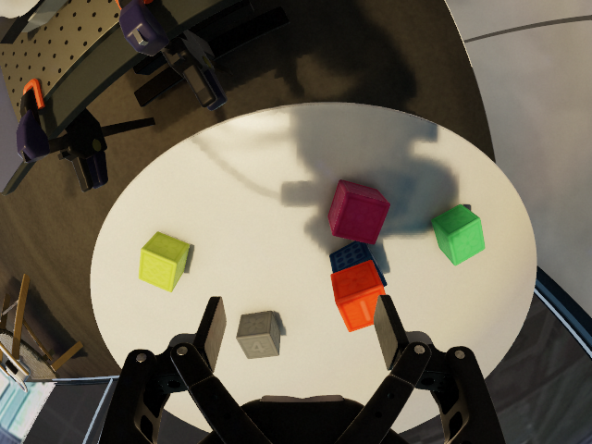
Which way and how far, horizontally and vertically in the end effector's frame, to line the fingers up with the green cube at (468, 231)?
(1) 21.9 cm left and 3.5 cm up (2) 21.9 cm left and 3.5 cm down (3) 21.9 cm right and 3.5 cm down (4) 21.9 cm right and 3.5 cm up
(3) 21.9 cm right and 3.5 cm down
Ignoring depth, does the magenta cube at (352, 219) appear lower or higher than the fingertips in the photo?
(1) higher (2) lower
(1) higher
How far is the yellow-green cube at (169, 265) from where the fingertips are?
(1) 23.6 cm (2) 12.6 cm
(1) 23.6 cm
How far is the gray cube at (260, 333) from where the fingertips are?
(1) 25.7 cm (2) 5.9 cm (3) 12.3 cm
(1) 25.7 cm
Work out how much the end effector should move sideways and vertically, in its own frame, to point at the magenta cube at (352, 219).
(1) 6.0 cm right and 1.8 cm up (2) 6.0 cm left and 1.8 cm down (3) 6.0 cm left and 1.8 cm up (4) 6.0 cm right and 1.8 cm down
(4) 6.0 cm right and 1.8 cm down
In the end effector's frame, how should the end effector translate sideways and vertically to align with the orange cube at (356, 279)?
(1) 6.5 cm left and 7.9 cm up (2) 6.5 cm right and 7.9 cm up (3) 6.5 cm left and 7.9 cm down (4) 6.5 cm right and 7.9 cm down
(4) 6.5 cm right and 7.9 cm down
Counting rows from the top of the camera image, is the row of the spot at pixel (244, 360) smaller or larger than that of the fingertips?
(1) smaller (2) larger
(2) larger
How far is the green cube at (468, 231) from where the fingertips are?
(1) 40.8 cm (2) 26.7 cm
(2) 26.7 cm
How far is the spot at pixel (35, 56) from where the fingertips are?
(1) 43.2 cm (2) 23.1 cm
(1) 43.2 cm
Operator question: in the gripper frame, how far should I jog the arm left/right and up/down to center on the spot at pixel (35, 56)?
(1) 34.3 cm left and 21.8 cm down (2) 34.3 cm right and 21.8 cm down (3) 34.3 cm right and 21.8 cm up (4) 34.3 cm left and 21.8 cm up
(4) 34.3 cm left and 21.8 cm up
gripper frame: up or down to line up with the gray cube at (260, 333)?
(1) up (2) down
(2) down
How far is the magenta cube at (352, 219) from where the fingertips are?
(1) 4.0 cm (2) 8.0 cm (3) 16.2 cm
(3) 16.2 cm
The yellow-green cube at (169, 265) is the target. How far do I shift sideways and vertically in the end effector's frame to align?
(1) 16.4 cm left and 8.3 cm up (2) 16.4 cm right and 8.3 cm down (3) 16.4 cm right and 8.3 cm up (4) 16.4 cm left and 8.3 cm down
(4) 16.4 cm left and 8.3 cm down
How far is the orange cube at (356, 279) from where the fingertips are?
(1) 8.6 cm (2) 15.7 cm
(2) 15.7 cm
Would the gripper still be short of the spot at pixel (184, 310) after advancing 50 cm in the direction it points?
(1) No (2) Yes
(1) No
